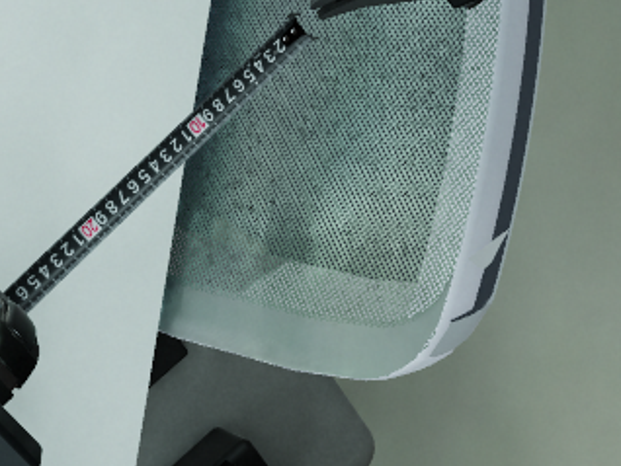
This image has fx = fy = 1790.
- depth at the surface at x=137, y=82: 4.7 feet
- sensor-to-surface at x=389, y=18 distance: 4.6 feet
- the surface at x=219, y=381 depth from viewpoint: 6.8 feet
- estimated depth of the surface at x=127, y=431: 4.8 feet
- camera depth of the surface at x=479, y=160: 4.4 feet
- the surface at x=258, y=41 depth estimate: 4.8 feet
- depth at the surface at x=94, y=396: 4.7 feet
